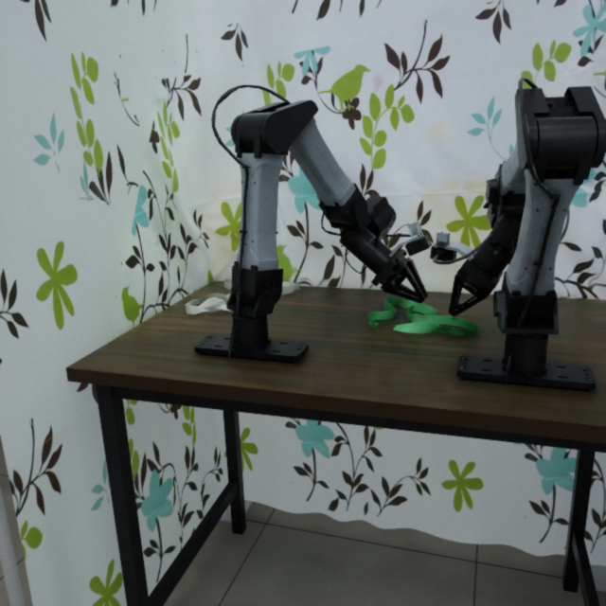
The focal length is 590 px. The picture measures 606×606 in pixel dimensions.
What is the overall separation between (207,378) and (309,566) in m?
0.864

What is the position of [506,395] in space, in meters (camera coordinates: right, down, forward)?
(0.300, 0.136, 0.875)

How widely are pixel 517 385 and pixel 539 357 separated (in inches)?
2.14

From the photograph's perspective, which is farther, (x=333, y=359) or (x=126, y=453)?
(x=126, y=453)

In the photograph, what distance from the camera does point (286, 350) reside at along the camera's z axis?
40.63 inches

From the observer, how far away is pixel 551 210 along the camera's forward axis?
2.548ft

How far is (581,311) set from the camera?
4.066 feet

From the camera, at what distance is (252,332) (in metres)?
1.027

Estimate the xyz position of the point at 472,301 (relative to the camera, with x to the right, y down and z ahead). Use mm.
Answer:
(302, -3, 1058)

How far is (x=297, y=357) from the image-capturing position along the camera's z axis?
1.009 m

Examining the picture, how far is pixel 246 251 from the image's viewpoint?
101.5 cm

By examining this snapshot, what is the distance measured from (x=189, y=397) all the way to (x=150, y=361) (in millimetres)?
103

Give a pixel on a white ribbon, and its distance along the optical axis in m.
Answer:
[216,305], 1.287 m

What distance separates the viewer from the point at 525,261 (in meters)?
0.839

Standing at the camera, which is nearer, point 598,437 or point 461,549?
point 598,437

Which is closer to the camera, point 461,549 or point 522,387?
point 522,387

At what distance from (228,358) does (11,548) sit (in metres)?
0.472

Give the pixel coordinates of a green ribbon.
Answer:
[426,324]

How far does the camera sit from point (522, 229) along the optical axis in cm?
83.8
